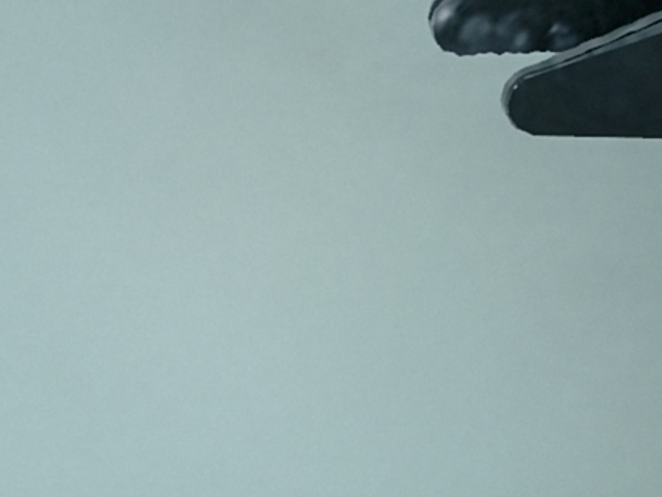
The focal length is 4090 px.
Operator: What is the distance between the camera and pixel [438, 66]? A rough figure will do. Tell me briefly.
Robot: Pixel [438, 66] lies at roughly 27 inches from the camera.
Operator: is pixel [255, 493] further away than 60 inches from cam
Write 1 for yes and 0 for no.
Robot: 0
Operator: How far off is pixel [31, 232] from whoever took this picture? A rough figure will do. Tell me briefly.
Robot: The z-distance from the camera to pixel [31, 232] is 27 inches.
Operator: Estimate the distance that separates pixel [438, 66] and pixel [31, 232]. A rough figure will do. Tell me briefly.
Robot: The real-world distance between pixel [438, 66] and pixel [31, 232] is approximately 3 inches.
